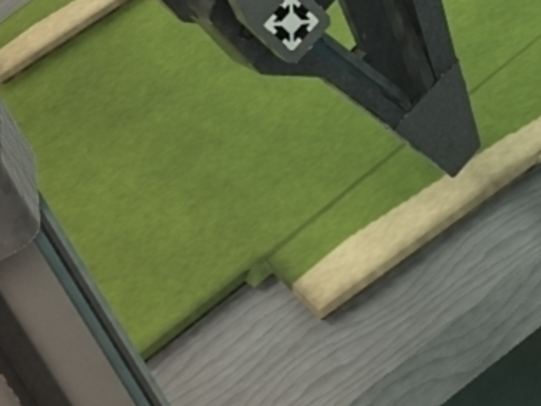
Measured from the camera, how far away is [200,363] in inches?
27.90

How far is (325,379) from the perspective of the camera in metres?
0.676

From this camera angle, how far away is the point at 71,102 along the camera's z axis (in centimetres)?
86.0

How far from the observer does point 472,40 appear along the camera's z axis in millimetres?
771

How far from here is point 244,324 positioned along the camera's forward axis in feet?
2.342

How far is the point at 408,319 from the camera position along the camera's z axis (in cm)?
68.0

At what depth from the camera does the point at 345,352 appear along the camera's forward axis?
0.681m

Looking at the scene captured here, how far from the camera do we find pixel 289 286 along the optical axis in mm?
713

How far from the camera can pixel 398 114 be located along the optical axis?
25.79 inches
